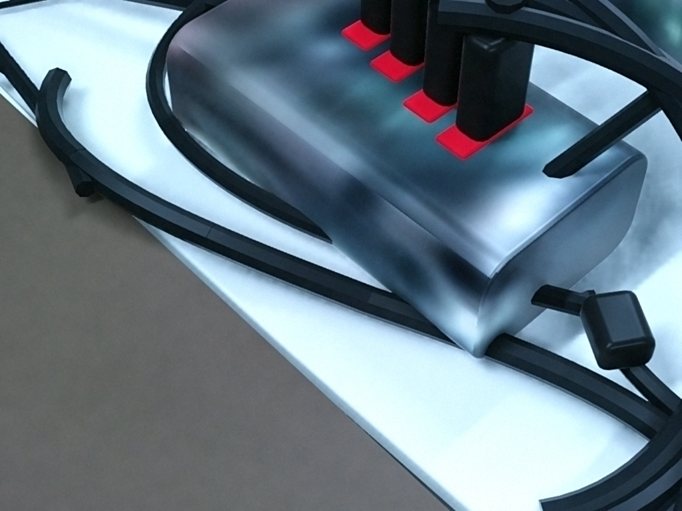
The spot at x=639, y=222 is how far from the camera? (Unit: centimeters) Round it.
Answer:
30
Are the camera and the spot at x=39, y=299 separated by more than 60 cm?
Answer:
no
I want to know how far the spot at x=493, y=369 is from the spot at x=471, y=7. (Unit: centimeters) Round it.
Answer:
8
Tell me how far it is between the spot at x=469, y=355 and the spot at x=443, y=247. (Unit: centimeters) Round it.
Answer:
3
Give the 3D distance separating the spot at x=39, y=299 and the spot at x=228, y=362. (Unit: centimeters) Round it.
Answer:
5
